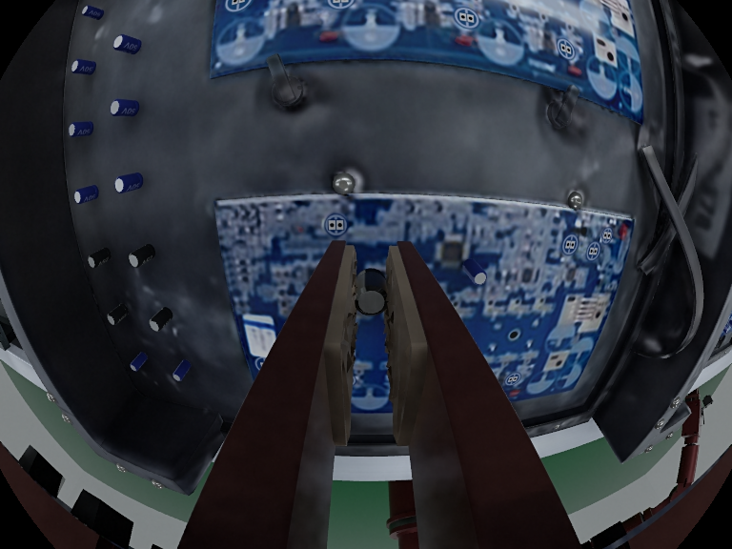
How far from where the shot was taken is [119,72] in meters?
0.060

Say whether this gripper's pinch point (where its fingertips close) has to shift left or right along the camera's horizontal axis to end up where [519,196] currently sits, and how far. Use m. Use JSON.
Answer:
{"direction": "right", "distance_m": 0.050}

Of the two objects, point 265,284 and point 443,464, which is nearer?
point 443,464

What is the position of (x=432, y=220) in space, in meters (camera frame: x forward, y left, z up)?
(0.085, -0.020, 0.016)

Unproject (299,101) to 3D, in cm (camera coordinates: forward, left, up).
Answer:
(7.2, 1.9, 5.1)

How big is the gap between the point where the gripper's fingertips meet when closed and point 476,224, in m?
0.041

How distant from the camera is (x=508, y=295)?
0.095m

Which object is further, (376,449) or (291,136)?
(376,449)

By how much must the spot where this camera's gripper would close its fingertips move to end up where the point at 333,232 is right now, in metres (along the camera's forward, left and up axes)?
(0.014, 0.011, 0.016)

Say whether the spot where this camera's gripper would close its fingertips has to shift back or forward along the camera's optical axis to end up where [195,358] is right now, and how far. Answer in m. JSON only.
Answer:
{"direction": "forward", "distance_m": 0.039}

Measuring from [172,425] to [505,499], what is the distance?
16.2 cm

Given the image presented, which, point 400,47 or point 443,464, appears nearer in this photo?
point 443,464

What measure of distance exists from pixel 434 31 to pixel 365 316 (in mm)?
96

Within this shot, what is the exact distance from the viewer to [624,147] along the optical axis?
7.1 cm

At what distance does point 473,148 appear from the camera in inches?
3.03

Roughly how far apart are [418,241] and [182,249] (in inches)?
3.31

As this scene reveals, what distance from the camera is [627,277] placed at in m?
0.094

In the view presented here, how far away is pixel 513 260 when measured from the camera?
0.090m

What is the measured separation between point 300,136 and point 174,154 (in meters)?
0.046

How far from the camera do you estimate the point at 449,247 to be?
0.088m

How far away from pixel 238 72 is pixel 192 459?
0.524ft

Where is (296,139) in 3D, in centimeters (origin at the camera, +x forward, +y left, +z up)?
(7.6, 2.0, 4.0)

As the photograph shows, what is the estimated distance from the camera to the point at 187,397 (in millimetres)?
124

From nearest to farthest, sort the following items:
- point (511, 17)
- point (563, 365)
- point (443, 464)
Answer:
point (443, 464) → point (511, 17) → point (563, 365)

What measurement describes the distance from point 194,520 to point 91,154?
0.451 feet

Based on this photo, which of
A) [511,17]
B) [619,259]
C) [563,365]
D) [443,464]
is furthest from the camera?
[563,365]

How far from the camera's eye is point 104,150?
72 mm
